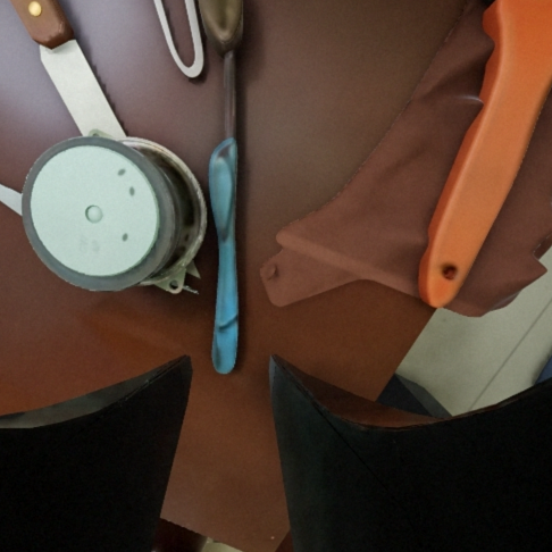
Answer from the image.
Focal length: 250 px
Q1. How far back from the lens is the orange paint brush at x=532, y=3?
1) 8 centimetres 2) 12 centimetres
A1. 2) 12 centimetres

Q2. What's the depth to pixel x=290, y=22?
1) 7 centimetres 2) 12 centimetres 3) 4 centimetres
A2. 2) 12 centimetres

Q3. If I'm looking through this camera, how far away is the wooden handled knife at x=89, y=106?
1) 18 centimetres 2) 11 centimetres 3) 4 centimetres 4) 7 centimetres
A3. 2) 11 centimetres

